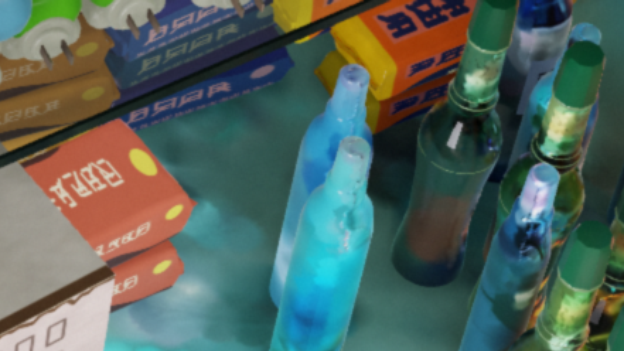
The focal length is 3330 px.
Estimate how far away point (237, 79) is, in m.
2.099
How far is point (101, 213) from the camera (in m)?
1.948
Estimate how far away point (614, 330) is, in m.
1.751
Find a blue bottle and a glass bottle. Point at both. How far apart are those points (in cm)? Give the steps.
Blue bottle: at (520, 245), depth ≈ 186.7 cm
Glass bottle: at (442, 162), depth ≈ 194.4 cm
Offset in the image plane ≈ 6.2 cm
Depth offset = 194.4 − 186.7 = 7.7 cm
Distance = √(offset in the image plane² + depth offset²) = √(6.2² + 7.7²) = 9.9 cm
